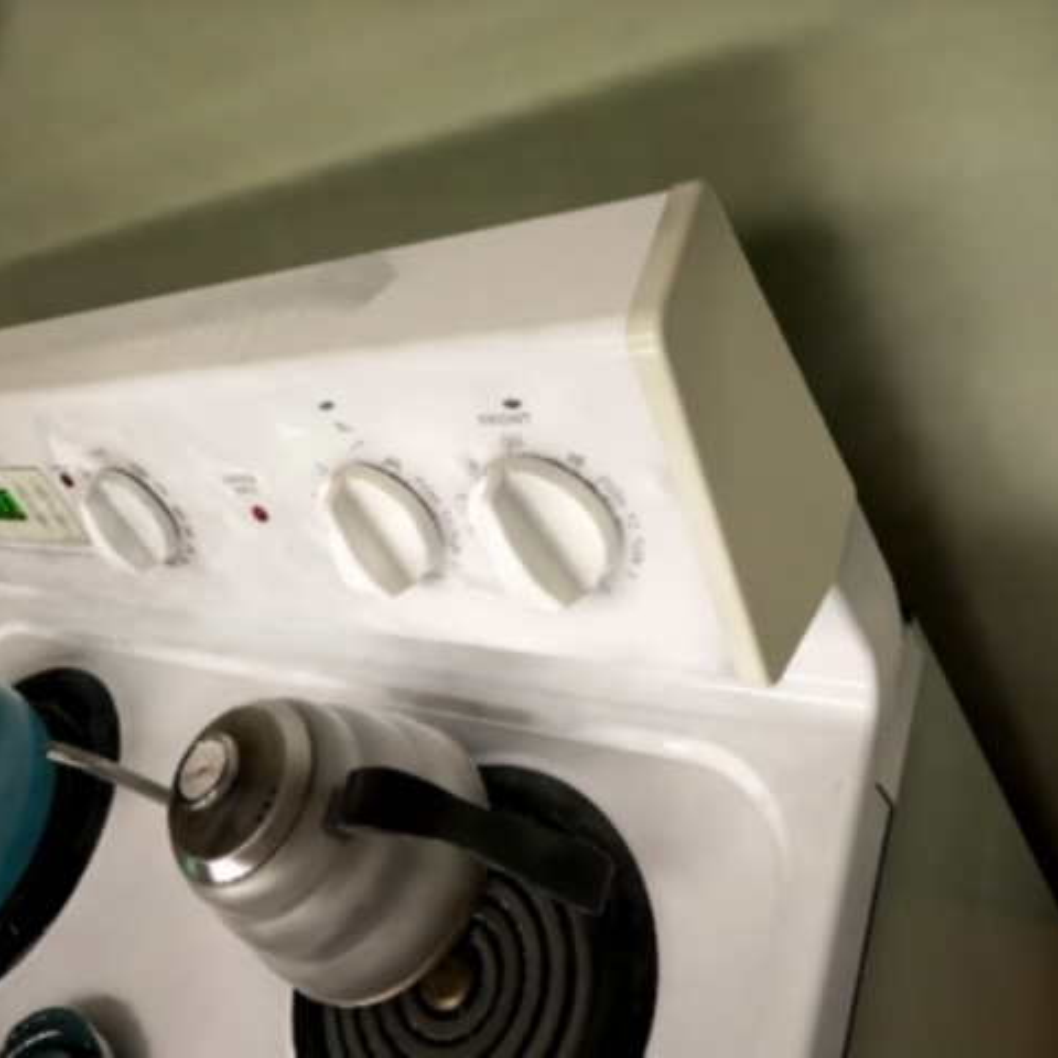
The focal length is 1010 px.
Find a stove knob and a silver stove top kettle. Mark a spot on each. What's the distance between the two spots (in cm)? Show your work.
Stove knob: pixel (549, 505), depth ≈ 31.2 cm
Silver stove top kettle: pixel (342, 860), depth ≈ 42.6 cm
Offset in the image plane ≈ 16.4 cm
Depth offset = 42.6 - 31.2 = 11.4 cm
Distance = sqrt(offset in the image plane^2 + depth offset^2) = sqrt(16.4^2 + 11.4^2) = 20.0 cm
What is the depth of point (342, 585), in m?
0.426
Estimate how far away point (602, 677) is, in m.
0.496
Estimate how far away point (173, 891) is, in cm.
59.3
